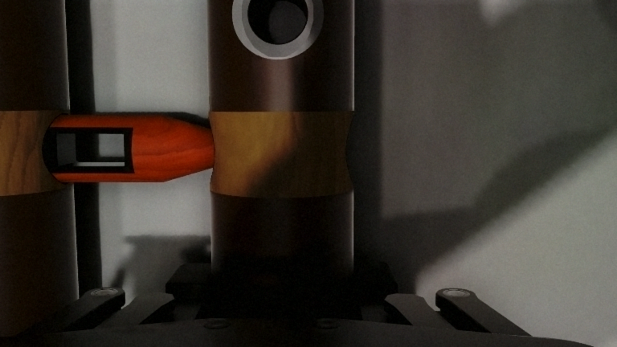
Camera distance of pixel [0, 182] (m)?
0.121 m.
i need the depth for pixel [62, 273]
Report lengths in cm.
Roughly 13.3 cm from the viewpoint.
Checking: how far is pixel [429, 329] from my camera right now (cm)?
Estimated at 9.2 cm.
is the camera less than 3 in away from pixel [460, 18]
no
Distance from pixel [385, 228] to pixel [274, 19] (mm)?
It's about 54 mm.
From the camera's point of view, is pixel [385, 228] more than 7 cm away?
yes
